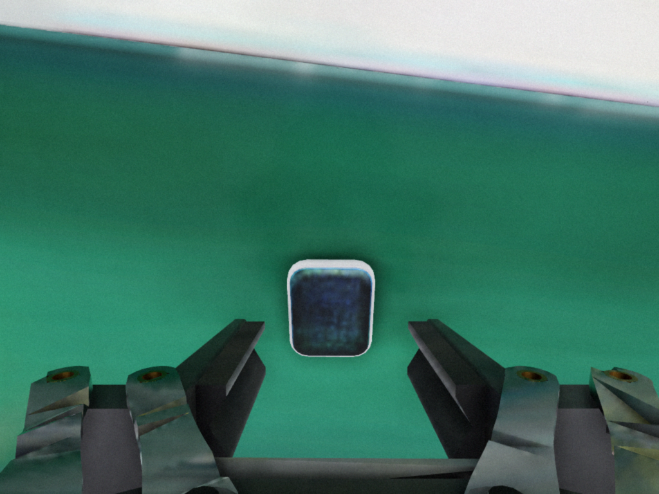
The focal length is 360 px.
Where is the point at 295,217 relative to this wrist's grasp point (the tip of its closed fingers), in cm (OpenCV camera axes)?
(-1.7, -5.2, 0.5)

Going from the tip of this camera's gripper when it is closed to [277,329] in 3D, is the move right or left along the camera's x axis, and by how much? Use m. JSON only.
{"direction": "left", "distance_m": 0.028}

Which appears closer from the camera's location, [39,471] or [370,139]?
[39,471]

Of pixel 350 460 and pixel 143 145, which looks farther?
pixel 143 145

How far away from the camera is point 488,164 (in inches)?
5.65

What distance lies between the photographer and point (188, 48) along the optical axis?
12.8cm

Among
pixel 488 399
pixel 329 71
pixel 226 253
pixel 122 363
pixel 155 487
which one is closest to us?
pixel 155 487

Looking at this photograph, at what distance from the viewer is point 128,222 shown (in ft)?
0.505

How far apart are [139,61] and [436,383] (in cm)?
15.1

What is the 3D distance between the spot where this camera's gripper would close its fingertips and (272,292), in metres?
0.039

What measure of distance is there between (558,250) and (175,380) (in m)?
0.158

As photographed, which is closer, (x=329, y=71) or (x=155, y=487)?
(x=155, y=487)

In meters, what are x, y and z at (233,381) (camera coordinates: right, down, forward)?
(-0.025, 0.035, 0.095)

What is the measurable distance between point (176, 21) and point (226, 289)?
0.106 meters

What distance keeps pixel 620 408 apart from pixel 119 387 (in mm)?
107

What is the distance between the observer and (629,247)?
15.7cm

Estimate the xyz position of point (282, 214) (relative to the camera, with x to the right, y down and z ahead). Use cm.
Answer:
(-2.0, -1.4, 15.2)

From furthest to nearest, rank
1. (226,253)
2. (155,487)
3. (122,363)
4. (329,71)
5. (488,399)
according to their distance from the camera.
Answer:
(122,363) → (226,253) → (329,71) → (488,399) → (155,487)

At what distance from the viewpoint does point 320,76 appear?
0.132 metres

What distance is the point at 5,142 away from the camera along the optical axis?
14.1cm

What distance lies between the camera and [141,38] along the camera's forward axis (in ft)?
0.410

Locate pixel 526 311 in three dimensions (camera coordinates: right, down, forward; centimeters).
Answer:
(9.2, 3.0, 17.0)

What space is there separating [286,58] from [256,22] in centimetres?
1.4

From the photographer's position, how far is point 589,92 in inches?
5.15

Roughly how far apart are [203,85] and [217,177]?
0.111 feet

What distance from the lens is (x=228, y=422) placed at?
0.322 ft

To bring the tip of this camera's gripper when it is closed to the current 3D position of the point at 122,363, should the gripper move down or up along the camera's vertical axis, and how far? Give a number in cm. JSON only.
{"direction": "down", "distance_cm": 2.0}
